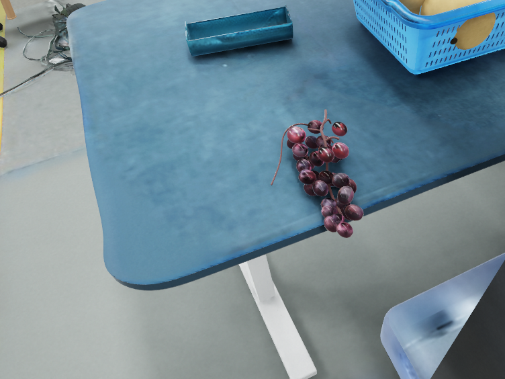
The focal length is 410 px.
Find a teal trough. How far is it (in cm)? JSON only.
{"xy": [197, 41], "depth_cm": 65.4}
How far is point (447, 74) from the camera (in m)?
0.609
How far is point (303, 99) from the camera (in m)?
0.601
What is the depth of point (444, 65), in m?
0.604
